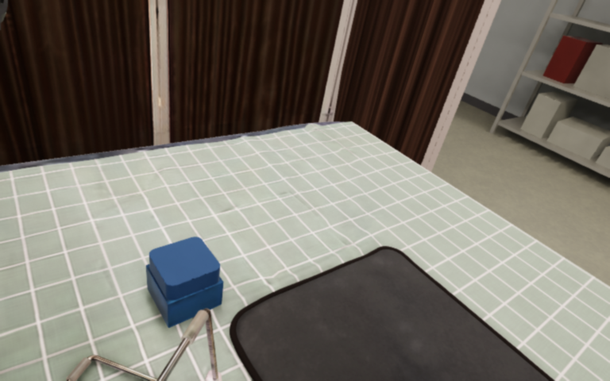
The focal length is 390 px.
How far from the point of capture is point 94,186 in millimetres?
591

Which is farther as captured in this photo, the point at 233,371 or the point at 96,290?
the point at 96,290

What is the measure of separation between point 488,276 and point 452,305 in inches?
4.27

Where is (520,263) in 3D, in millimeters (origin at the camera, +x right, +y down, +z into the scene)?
(341, 116, 615)

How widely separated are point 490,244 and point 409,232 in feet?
0.461

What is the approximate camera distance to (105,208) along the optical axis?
0.553 meters

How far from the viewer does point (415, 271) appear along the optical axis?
548mm

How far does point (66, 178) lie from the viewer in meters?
0.594

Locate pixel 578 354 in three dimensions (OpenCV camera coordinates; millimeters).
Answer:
(339, 203, 482)

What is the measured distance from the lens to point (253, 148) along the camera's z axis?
2.534ft

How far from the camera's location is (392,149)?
0.892 m

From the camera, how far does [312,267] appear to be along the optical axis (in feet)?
1.724

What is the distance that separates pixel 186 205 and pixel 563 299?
1.875 feet

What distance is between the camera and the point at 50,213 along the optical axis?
52.7 cm

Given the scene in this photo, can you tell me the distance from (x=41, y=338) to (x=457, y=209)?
2.119 feet

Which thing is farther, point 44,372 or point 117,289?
point 117,289

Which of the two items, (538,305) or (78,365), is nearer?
(78,365)
